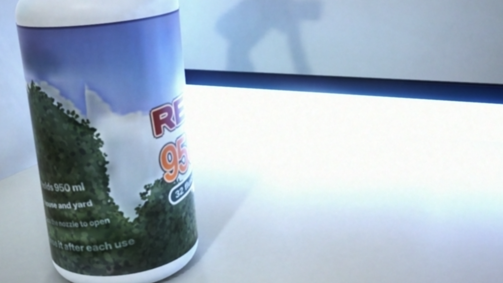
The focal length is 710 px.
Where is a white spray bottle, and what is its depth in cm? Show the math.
Position in the image: (109, 20)
Endpoints: (28, 100), (185, 87)
Span in pixels = √((185 − 28)² + (100 − 87)²) = 158 px
Real span ≈ 8.2 cm
Depth = focal length × real span ÷ span in pixels = 710 × 8.2 ÷ 158 = 36.8 cm
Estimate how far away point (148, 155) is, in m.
0.363
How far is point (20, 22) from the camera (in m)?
0.357
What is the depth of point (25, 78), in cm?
37.2
